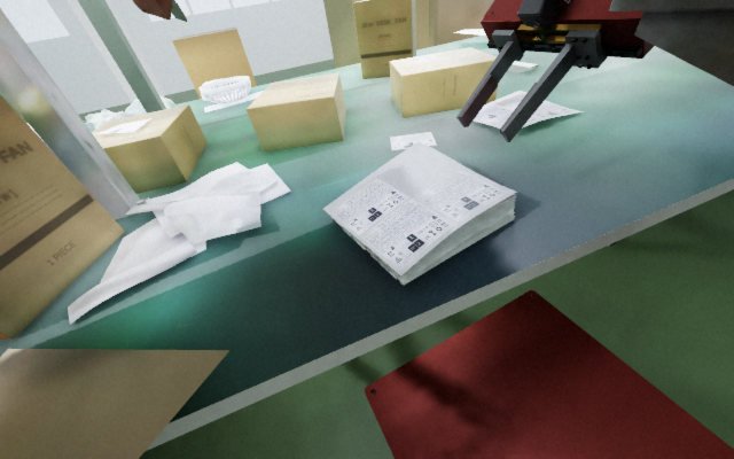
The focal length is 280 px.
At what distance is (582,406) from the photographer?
23.50 inches

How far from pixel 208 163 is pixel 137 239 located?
0.779 ft

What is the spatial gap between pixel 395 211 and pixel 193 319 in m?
0.237

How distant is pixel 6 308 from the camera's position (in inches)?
11.36

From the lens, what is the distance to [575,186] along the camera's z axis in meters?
0.364

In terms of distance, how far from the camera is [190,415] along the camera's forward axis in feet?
0.709

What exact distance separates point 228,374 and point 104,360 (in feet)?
0.415

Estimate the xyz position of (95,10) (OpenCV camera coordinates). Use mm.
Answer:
(-598, -482, 616)

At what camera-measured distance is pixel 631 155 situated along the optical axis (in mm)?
402

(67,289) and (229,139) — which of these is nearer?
(67,289)

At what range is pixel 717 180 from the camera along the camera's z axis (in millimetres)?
336

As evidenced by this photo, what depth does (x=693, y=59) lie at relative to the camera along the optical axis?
0.516ft

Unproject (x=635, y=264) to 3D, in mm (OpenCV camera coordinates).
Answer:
(1103, 143, 1145)

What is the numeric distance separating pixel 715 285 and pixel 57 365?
1756mm

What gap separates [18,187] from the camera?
1.007 feet

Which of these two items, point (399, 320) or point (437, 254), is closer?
point (399, 320)

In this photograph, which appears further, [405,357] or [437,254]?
[405,357]
